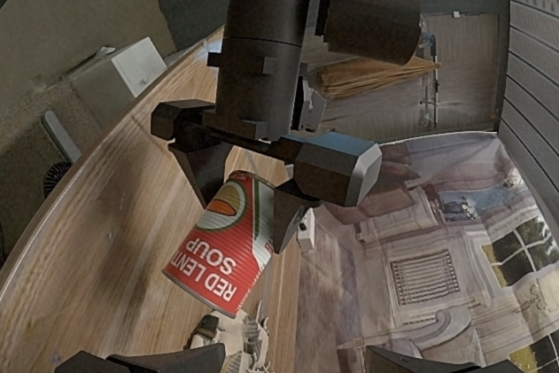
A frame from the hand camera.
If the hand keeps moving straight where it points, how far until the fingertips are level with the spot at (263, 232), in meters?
Around 0.05 m.
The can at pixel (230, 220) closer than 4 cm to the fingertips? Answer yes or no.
No.
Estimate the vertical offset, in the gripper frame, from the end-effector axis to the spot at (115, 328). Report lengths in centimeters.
4 cm down.
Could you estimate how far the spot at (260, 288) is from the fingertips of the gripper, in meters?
Around 0.44 m.
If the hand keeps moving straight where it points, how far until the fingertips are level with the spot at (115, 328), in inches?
Around 2 in.
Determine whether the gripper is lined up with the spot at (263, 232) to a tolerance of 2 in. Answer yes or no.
No.
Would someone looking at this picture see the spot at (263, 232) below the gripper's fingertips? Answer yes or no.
No.
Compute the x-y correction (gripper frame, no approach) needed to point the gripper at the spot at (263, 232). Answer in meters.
0.02 m to the left, 0.07 m up.
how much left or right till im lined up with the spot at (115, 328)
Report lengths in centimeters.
17 cm to the left.
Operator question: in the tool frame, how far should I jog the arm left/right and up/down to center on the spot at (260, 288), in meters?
0.09 m to the left, 0.12 m down.
